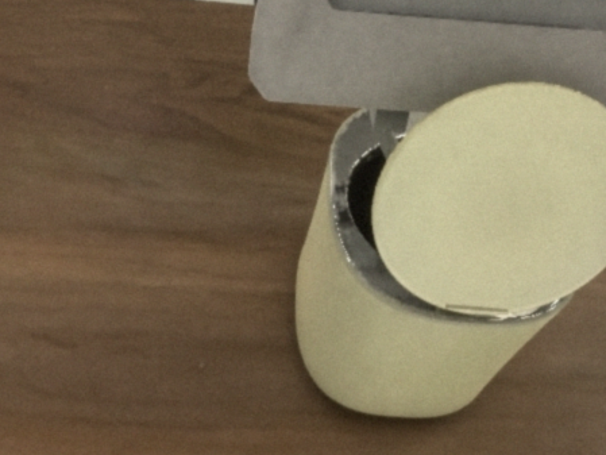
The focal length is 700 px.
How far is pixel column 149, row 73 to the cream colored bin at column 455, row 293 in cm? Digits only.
36.3
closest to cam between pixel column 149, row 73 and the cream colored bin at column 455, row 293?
cream colored bin at column 455, row 293
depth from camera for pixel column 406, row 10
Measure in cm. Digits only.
26.3
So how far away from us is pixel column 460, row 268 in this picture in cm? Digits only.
27.7
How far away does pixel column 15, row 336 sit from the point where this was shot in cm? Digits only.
44.0
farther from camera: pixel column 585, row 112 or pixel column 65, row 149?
pixel column 65, row 149
